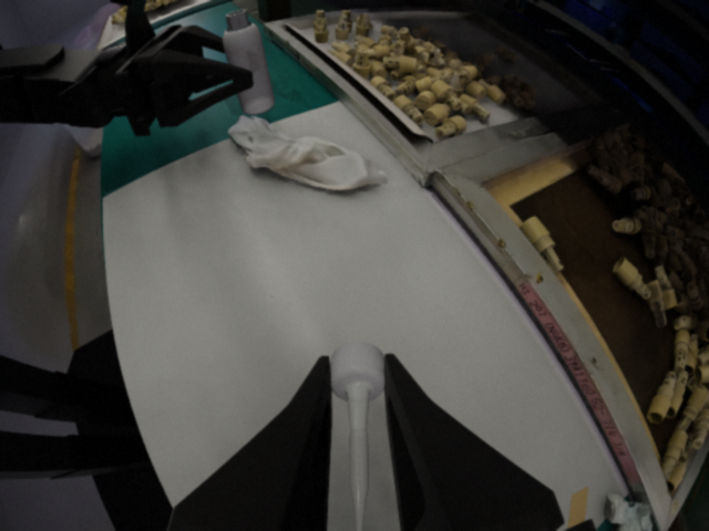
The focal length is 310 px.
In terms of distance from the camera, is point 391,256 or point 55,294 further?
point 55,294

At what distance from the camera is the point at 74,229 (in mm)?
1063

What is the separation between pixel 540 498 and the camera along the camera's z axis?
3.5 cm

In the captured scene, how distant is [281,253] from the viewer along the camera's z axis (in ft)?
0.780

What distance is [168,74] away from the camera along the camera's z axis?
17.4 centimetres

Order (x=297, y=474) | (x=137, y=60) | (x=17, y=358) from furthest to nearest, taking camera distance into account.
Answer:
1. (x=17, y=358)
2. (x=137, y=60)
3. (x=297, y=474)

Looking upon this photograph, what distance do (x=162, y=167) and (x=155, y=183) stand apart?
0.071 ft

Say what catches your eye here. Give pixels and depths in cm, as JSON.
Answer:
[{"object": "white cloth", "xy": [263, 144], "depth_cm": 25.7}, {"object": "bottle", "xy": [249, 56], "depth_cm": 19.0}, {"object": "crumpled white tissue", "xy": [614, 508], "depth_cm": 13.1}]

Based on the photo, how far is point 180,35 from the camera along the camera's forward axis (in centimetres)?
18.7

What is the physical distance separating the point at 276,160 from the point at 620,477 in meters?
0.411

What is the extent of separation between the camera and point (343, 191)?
266mm

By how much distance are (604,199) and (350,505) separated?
400 mm

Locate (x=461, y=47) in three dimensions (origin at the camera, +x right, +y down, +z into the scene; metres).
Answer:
(0.187, -0.382, 0.434)

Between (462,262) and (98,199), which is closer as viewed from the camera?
(462,262)

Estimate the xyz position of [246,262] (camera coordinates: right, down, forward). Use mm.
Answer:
(-84, -2, 233)

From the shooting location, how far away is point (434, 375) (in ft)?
0.659

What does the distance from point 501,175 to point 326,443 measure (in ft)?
0.849

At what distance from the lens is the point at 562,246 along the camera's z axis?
24.7cm
